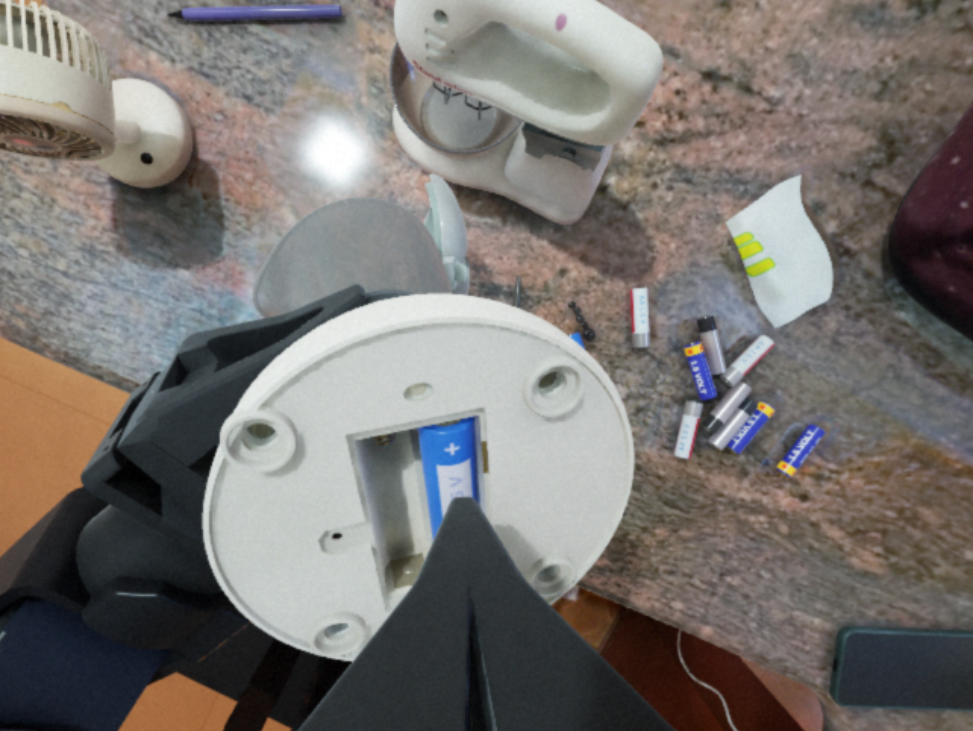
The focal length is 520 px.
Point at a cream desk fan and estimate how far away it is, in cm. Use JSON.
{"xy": [56, 120], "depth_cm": 28.4}
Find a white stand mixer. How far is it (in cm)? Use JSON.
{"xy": [567, 64], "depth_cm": 28.3}
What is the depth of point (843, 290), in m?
0.45
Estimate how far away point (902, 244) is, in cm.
40.9
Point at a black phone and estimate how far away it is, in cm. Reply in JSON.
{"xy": [875, 680], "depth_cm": 48.3}
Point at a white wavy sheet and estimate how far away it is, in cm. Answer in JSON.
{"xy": [782, 294], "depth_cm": 44.5}
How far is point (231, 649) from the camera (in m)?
1.13
